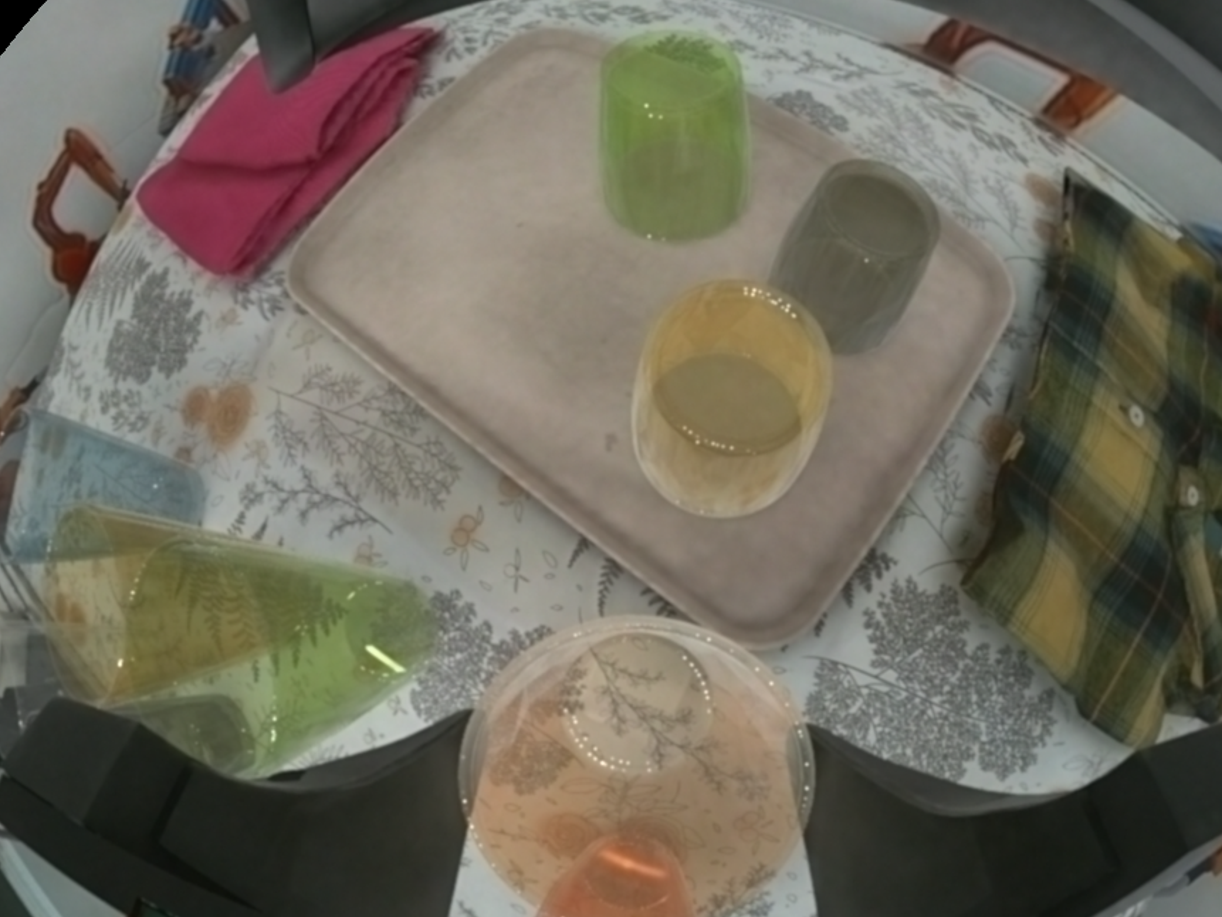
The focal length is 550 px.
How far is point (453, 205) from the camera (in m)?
0.278
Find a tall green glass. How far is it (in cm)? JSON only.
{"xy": [251, 669], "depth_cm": 19.7}
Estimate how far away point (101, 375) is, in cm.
30.7
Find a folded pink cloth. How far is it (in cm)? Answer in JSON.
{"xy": [239, 212], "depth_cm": 27.1}
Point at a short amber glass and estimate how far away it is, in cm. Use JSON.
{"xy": [734, 354], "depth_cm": 17.0}
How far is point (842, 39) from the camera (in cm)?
26.9
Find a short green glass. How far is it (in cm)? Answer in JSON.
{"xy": [694, 148], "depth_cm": 19.6}
